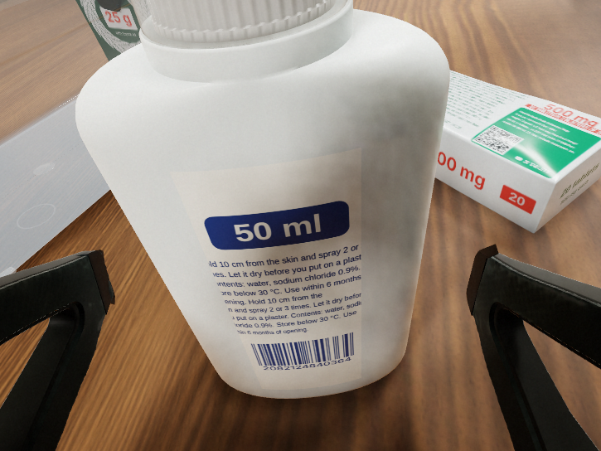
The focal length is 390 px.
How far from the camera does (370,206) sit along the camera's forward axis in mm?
66

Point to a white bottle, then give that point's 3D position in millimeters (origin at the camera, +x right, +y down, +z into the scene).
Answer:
[353, 101], at (7, -16, 52)

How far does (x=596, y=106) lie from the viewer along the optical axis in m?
0.21

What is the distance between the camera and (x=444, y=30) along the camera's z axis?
0.31 meters

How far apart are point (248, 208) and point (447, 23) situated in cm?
33.0

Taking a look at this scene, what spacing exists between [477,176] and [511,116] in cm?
3.0

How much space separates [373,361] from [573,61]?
9.93 inches

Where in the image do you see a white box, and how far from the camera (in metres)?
(509, 177), 0.148 metres

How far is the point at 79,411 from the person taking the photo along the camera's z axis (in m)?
0.12

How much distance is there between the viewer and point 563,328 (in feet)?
0.21

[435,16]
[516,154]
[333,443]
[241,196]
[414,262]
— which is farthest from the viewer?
[435,16]

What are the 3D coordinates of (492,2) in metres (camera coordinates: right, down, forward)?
(0.168, -0.195, 0.342)

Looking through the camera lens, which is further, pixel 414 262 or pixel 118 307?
pixel 118 307

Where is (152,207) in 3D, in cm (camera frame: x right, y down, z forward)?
(-2.4, -0.3, 6.5)

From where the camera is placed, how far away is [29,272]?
7.6cm

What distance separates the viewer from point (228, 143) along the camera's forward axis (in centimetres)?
5.4

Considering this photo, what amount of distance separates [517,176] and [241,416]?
0.13 meters

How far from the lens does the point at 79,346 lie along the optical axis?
0.285ft

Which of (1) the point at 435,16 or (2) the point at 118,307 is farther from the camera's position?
(1) the point at 435,16
